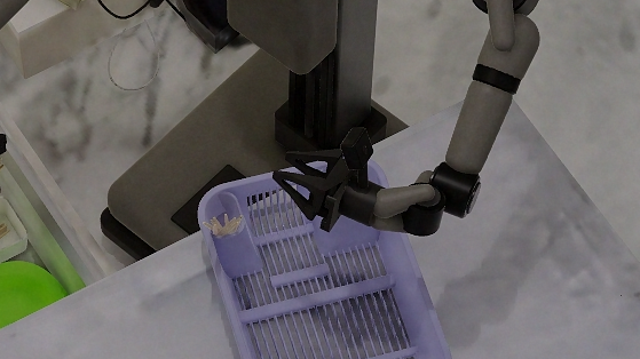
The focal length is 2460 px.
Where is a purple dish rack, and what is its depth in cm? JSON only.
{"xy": [393, 252], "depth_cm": 351.8}
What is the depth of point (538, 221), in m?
3.590
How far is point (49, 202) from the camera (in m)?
3.858
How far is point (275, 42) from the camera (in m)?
3.813
